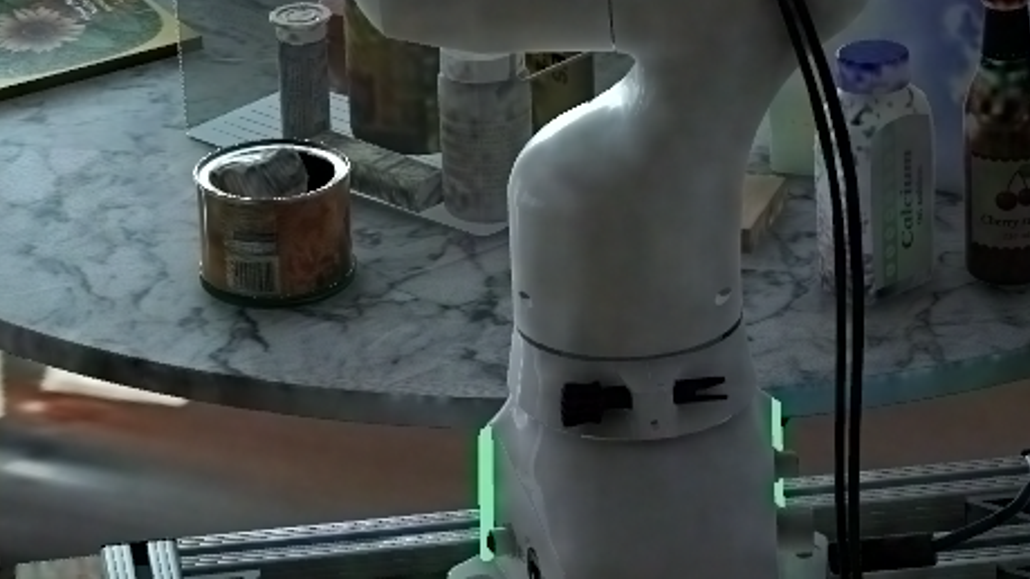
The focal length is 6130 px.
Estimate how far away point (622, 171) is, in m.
2.864
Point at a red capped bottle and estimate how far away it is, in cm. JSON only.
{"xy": [1010, 254], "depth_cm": 330.0}
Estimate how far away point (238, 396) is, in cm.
326.4
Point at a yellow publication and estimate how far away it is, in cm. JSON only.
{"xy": [77, 23], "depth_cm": 371.3}
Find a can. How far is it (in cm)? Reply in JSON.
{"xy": [252, 212], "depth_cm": 331.6}
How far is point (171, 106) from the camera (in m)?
3.614
